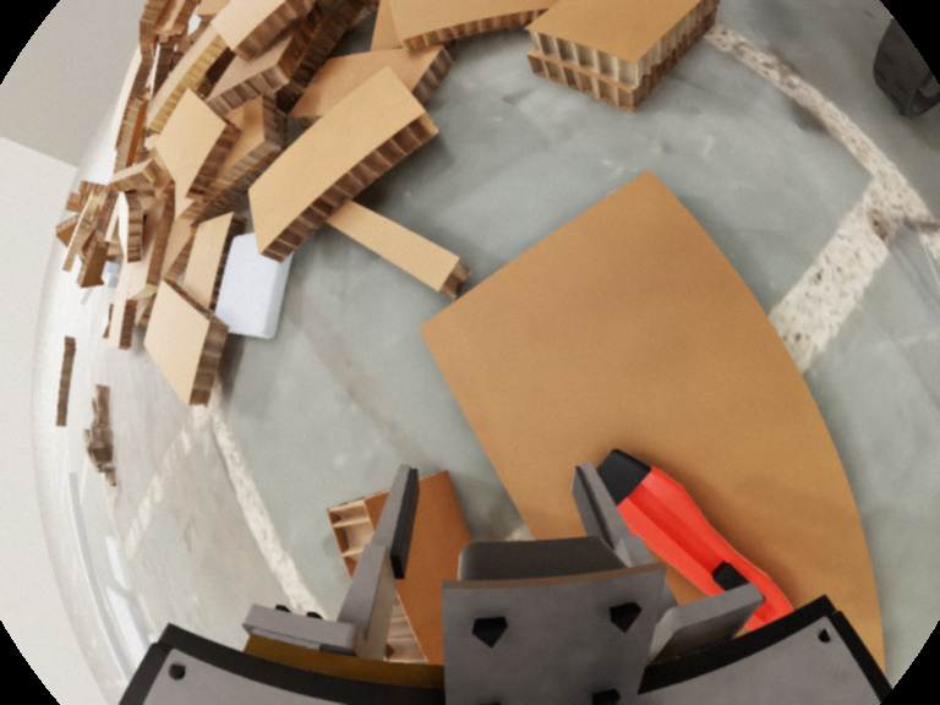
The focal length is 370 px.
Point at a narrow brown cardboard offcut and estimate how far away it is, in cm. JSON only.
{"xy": [376, 229], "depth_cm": 26.1}
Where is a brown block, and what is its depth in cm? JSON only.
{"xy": [211, 255], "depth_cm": 35.7}
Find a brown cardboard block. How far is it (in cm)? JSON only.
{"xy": [283, 212], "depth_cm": 26.9}
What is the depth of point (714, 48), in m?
0.20
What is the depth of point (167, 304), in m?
0.35
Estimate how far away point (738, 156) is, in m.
0.19
